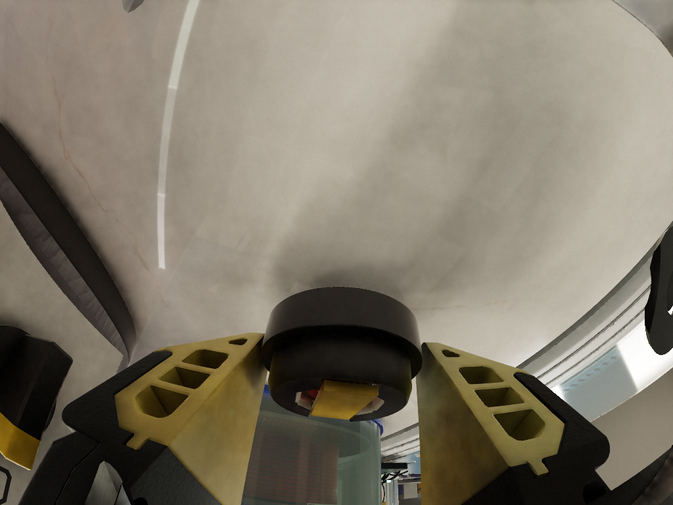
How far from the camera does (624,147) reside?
6.4 centimetres

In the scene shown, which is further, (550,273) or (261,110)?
(550,273)

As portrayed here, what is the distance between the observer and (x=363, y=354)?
70mm

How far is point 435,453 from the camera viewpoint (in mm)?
66

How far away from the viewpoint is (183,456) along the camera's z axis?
0.040 m

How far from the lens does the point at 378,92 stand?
2.58 inches

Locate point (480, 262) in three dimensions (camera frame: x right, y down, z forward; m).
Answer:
(0.054, 0.004, 0.102)

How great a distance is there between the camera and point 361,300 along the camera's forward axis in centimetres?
7.8

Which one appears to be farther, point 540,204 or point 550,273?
point 550,273

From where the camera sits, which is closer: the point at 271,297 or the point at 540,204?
the point at 540,204

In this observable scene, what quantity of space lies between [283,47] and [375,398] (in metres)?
0.101

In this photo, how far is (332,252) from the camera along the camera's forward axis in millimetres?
101

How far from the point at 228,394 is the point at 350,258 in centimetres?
6.0

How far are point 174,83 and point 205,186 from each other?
34 millimetres

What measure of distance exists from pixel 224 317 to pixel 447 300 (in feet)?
0.332

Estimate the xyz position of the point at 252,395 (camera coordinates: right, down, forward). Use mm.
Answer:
(-26, 44, 80)

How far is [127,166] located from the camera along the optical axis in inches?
3.09
